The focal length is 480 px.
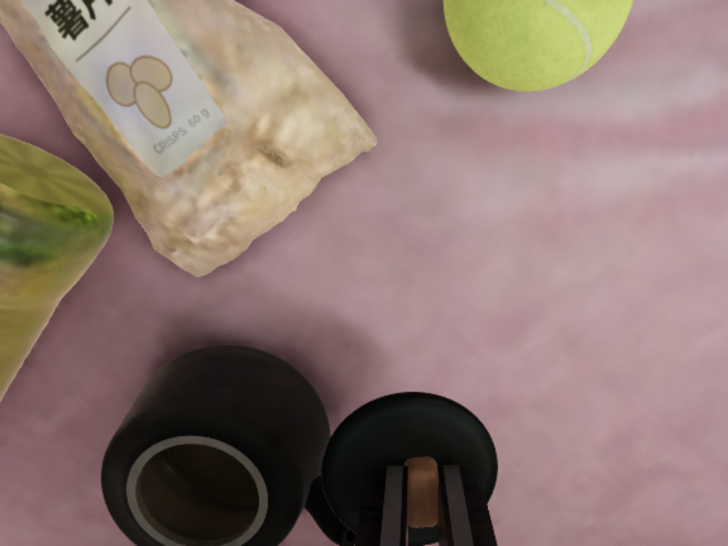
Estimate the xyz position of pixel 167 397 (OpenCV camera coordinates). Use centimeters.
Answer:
(-8.0, 5.1, 20.4)

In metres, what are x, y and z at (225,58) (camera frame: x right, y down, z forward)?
(-0.053, -0.083, 0.192)

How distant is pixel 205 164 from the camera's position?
192mm

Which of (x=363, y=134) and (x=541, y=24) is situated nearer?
(x=541, y=24)

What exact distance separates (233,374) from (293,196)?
0.082 metres

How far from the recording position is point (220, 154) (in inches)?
7.57

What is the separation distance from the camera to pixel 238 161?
19.3cm

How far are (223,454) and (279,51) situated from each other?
20.0 centimetres

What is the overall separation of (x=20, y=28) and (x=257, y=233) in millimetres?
122

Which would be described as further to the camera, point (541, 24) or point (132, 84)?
point (132, 84)

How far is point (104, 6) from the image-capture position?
192 millimetres

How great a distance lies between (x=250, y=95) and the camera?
0.192 meters

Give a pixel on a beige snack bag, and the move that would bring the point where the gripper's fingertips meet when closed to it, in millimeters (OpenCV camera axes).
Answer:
[124,76], offset (-110, -148, 44)

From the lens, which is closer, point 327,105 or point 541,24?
point 541,24

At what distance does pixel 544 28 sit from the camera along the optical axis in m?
0.145

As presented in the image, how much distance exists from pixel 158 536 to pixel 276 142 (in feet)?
0.566

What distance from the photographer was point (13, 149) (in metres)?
0.201

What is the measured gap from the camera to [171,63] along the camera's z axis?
0.189 m
